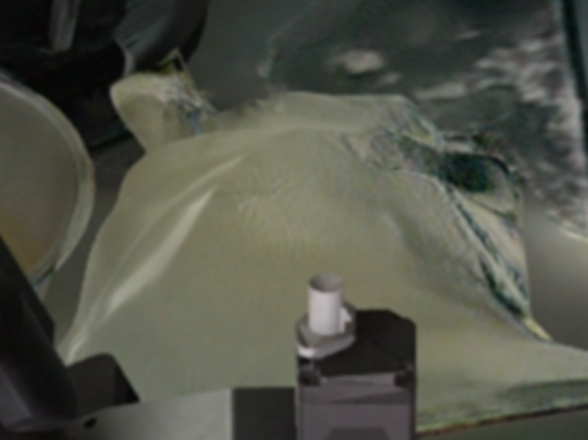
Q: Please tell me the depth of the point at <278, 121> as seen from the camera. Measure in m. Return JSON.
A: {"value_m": 1.46}
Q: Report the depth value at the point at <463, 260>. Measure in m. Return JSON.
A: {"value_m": 1.40}
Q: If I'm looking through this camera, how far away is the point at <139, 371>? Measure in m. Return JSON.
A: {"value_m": 1.35}
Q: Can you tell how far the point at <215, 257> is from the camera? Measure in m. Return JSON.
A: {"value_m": 1.37}
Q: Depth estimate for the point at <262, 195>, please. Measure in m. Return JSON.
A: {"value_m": 1.38}
